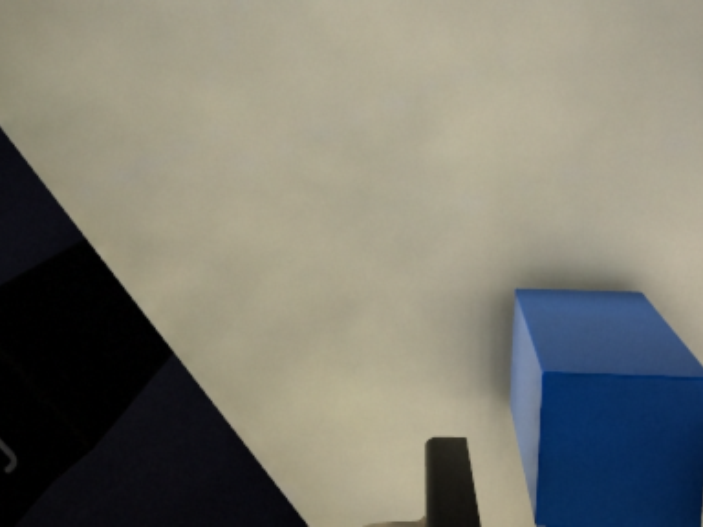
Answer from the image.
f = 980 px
Q: Which one is more in the foreground, point <685, 205> or the blue block near <586, 365>?
(A) point <685, 205>
(B) the blue block near <586, 365>
A: B
Q: i need the depth for point <431, 268>
(A) 47 cm
(B) 23 cm
A: B
Q: Depth comparison between point <431, 518> and point <315, 94>: which is farther?
(A) point <315, 94>
(B) point <431, 518>
A: A
Q: how far apart the blue block near <586, 365> and point <431, 268>
(A) 2 cm
(B) 3 cm
(C) 1 cm
(D) 6 cm
A: D
Q: Can you measure point <99, 70> to point <149, 500>?
(A) 92 cm
(B) 60 cm
A: A
Q: please estimate depth for point <149, 500>
(A) 470 cm
(B) 225 cm
(C) 108 cm
A: C
Q: How far off is point <200, 83> from whoever took this picture?
(A) 4 cm
(B) 22 cm
(C) 12 cm
(D) 7 cm
A: B
Q: Please compute the straight-line distance between point <200, 83> and point <315, 94>. Round it.
A: 3 cm
